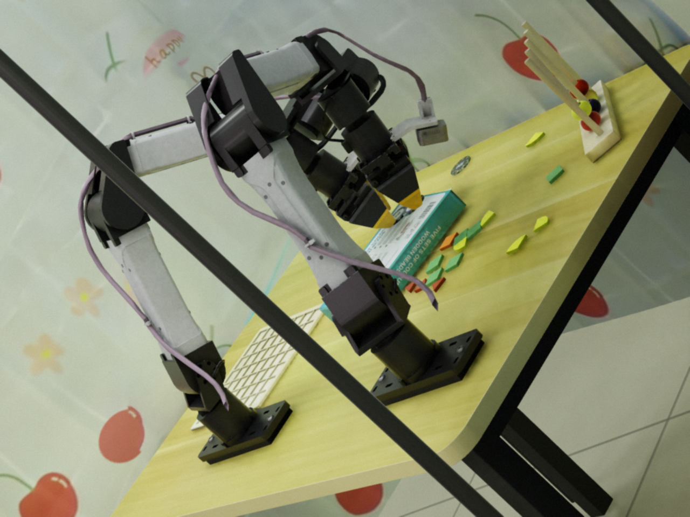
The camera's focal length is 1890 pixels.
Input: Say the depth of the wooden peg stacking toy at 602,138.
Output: Roughly 2.49 metres.
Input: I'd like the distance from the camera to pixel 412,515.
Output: Roughly 4.10 metres.
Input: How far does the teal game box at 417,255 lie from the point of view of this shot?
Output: Roughly 2.73 metres.
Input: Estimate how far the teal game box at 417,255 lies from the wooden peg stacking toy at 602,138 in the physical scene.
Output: Roughly 0.37 metres.
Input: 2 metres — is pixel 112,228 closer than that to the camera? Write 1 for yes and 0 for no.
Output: 0
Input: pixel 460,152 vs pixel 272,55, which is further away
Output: Pixel 460,152.
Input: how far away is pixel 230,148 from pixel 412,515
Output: Roughly 1.88 metres.
